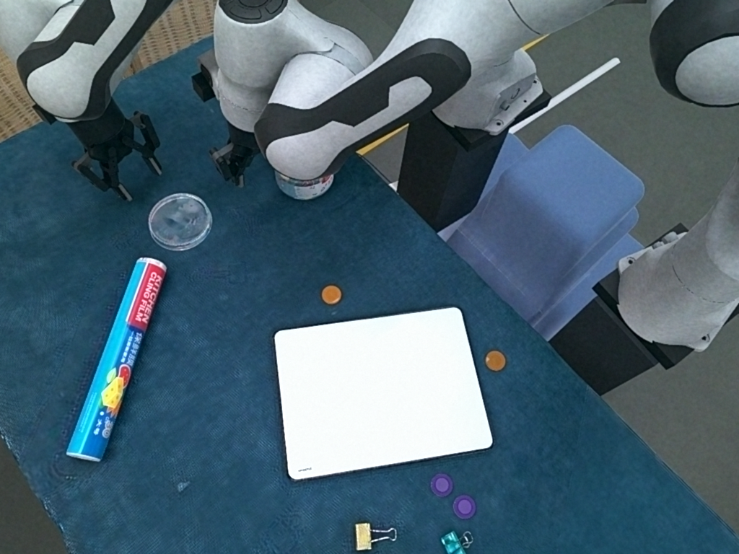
Work out whether the spot at [291, 359] or the spot at [580, 353] is the more distant one.
1. the spot at [580, 353] 2. the spot at [291, 359]
1.
How far away does the whiteboard at [355, 379] sit from the point where this was shot?
1. 87.8 centimeters 2. 60.0 centimeters 3. 41.0 centimeters 4. 128.6 centimeters
1.
What distance separates the yellow binder clip at [360, 537] from the camera?
1. 155.4 centimeters 2. 110.1 centimeters 3. 78.0 centimeters
3.
If I'm looking through this camera, how far away is the spot at [90, 70]?
1. 44.5 centimeters 2. 64.1 centimeters
2.
what is distance between the whiteboard at [355, 379] and the spot at [90, 70]
1. 27.1 centimeters 2. 53.3 centimeters 3. 13.8 centimeters 4. 7.0 centimeters
2.
What's the distance to the spot at [458, 149] from the camera position?
1. 55.9 centimeters 2. 108.1 centimeters
2.
How far from the yellow binder clip at [360, 537] is the spot at [580, 353]?
1. 55.2 centimeters 2. 17.3 centimeters 3. 9.7 centimeters 4. 30.9 centimeters
1.
How far is it from the spot at [291, 359] over to the spot at [458, 149]?
1. 5.4 centimeters 2. 11.3 centimeters 3. 50.0 centimeters 4. 23.8 centimeters
3.
